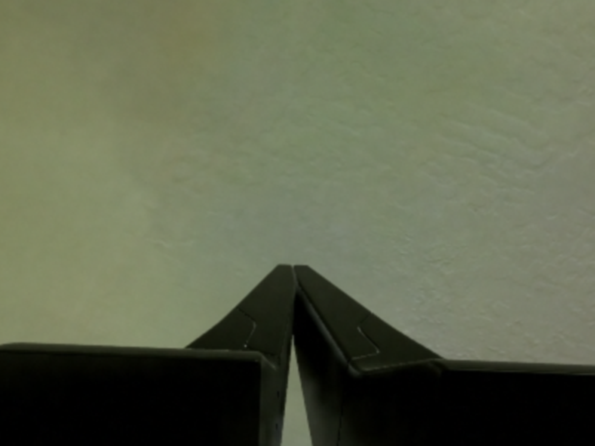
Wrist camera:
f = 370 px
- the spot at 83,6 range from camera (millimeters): 275
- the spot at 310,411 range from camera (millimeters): 79
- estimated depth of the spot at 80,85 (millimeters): 276
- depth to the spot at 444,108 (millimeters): 290
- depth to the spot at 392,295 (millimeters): 293
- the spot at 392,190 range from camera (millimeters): 290
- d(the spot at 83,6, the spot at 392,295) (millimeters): 333
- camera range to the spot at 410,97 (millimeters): 288
